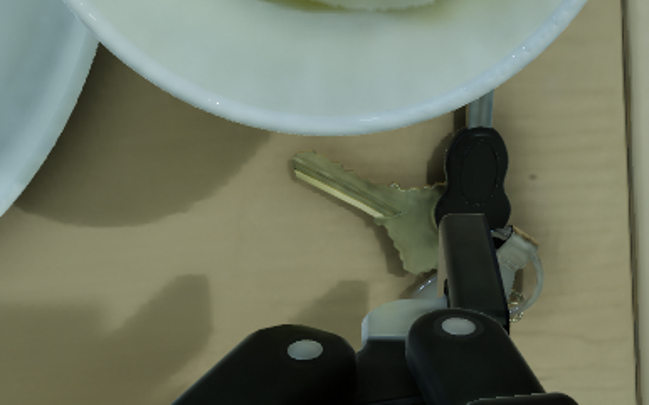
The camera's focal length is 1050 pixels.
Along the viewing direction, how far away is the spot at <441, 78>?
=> 16.6 cm.
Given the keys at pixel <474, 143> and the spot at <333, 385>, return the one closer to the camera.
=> The spot at <333, 385>.
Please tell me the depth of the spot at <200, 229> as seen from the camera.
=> 28.2 cm.
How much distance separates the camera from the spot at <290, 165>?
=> 27.3 cm.
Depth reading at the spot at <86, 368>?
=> 30.2 cm.
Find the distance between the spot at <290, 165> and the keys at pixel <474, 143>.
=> 4.9 cm.
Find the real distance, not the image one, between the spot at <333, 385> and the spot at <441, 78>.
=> 6.7 cm.
